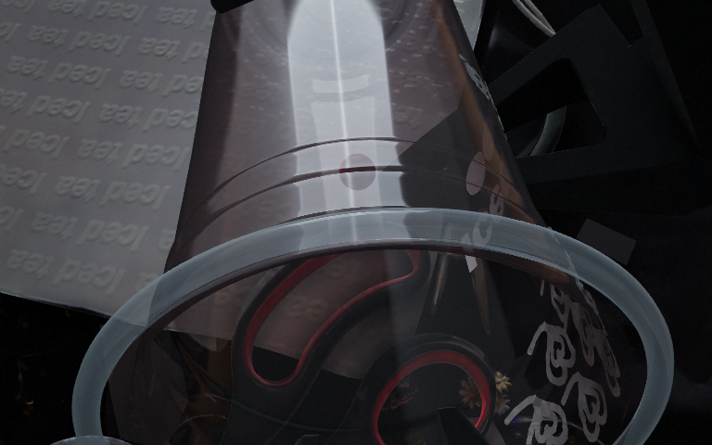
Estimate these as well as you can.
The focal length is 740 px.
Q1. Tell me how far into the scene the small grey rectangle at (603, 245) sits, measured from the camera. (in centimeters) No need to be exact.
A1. 28 centimeters

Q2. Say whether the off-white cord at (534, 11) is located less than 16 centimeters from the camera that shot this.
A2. no

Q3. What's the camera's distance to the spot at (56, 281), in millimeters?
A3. 260 millimeters

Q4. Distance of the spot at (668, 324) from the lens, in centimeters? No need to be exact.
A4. 27 centimeters

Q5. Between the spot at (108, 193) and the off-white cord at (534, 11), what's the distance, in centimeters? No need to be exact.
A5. 20 centimeters

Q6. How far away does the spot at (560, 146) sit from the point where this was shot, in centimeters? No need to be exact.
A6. 30 centimeters

